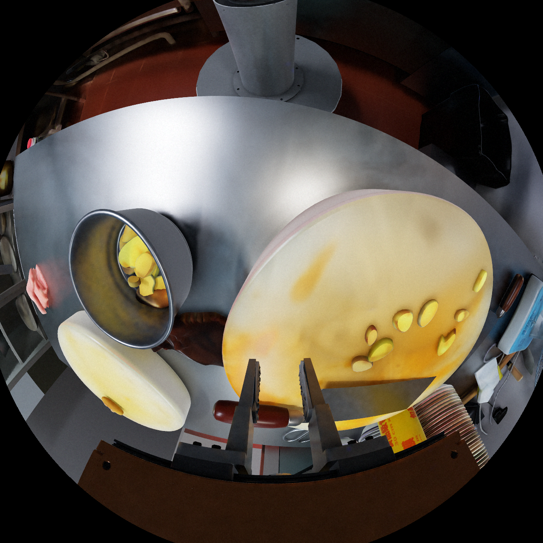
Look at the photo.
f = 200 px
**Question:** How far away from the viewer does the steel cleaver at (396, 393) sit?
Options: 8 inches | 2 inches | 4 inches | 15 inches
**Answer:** 8 inches

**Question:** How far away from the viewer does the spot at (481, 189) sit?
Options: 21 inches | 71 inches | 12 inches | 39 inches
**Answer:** 21 inches

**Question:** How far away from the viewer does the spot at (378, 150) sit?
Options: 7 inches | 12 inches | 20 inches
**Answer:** 7 inches

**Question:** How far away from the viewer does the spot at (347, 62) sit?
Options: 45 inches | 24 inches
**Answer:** 24 inches

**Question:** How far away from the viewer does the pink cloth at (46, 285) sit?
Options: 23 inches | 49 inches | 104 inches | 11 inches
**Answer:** 11 inches

